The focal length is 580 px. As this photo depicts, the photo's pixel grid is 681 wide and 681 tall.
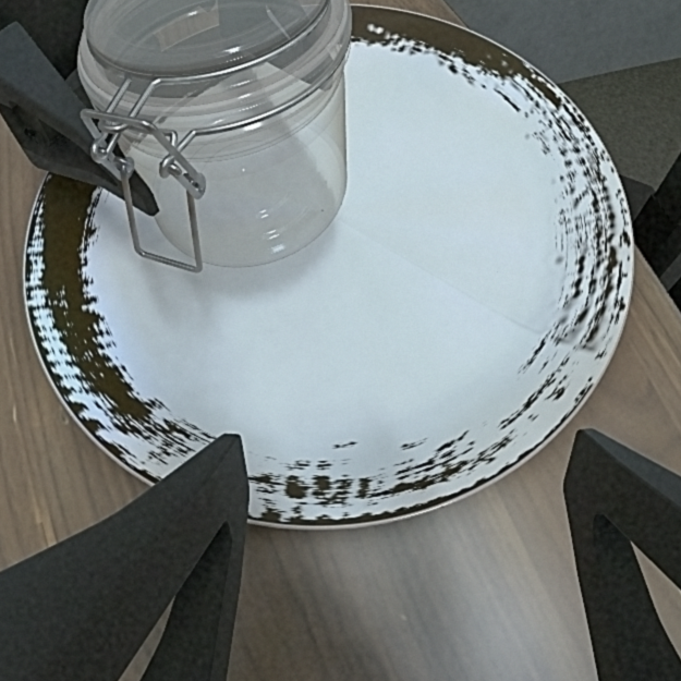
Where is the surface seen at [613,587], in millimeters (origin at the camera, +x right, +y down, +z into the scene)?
(40, 39, 76)

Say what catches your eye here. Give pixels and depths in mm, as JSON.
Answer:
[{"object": "clear container", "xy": [234, 171], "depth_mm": 149}]

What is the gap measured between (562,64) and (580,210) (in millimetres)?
1423

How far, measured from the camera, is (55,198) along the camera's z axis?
0.235 m

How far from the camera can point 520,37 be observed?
4.023 ft

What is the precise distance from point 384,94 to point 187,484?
0.805 ft

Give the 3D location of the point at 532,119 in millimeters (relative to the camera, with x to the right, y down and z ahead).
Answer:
(92, -105, 251)

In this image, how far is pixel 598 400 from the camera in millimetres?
208

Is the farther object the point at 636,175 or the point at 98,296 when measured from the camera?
the point at 636,175

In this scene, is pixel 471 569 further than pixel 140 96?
Yes

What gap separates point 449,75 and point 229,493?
0.828 ft

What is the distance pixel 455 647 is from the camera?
0.177 metres

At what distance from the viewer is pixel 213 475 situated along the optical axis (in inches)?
2.98

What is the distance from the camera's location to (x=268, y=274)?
230 mm

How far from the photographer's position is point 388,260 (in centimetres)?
23.1

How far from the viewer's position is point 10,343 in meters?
0.225

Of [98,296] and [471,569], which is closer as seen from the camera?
[471,569]

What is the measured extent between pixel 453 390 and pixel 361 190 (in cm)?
9.7
